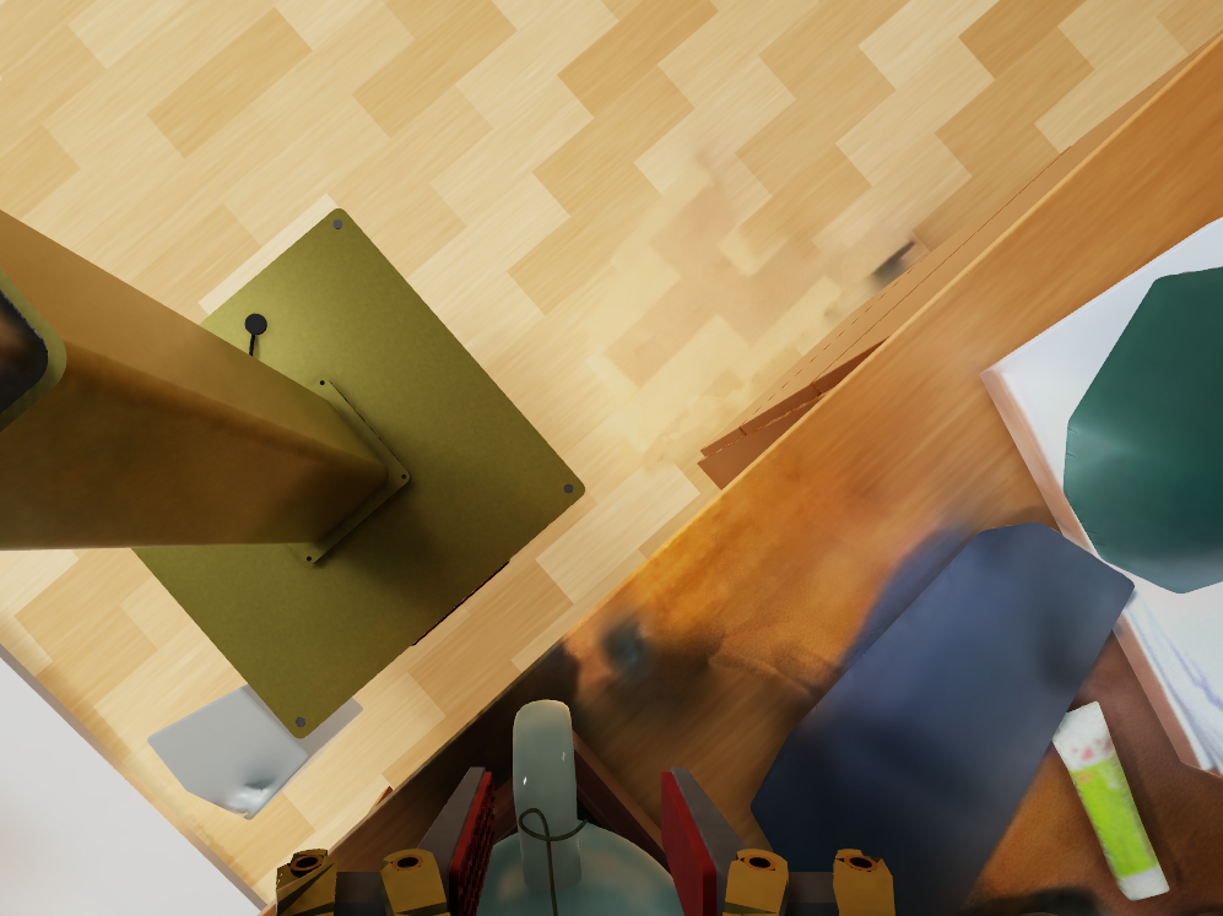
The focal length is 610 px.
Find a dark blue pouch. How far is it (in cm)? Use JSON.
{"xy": [958, 771], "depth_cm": 30.5}
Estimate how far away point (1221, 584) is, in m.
0.315
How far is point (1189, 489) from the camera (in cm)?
26.7
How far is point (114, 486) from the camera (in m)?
0.370
